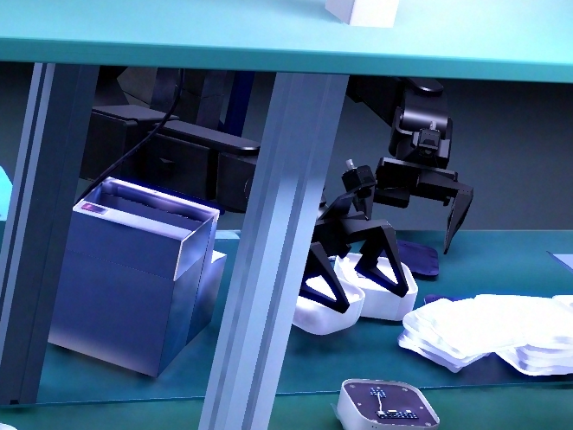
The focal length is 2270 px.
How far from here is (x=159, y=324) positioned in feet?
7.755

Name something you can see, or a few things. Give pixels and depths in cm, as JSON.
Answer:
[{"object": "white bag", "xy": [551, 324], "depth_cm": 262.4}]

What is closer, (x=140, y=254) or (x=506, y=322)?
(x=140, y=254)

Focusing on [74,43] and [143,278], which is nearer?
[74,43]

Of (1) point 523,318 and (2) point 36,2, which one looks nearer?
(2) point 36,2

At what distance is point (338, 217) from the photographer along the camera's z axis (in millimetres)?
2529

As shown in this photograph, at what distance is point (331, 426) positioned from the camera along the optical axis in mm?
2389

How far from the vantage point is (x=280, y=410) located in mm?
2400

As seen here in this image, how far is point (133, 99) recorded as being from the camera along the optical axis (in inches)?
115.52

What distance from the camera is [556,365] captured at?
262.3 centimetres

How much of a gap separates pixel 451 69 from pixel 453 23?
0.091 m

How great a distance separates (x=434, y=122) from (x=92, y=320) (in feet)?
2.128

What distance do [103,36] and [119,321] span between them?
87.5cm

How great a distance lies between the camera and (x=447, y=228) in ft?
9.533

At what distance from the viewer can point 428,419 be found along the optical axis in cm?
236.9

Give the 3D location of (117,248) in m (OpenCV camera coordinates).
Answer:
(-0.175, 0.035, 2.351)

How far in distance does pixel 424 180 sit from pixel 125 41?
1378mm

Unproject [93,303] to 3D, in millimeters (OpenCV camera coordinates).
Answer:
(-201, 92, 2378)
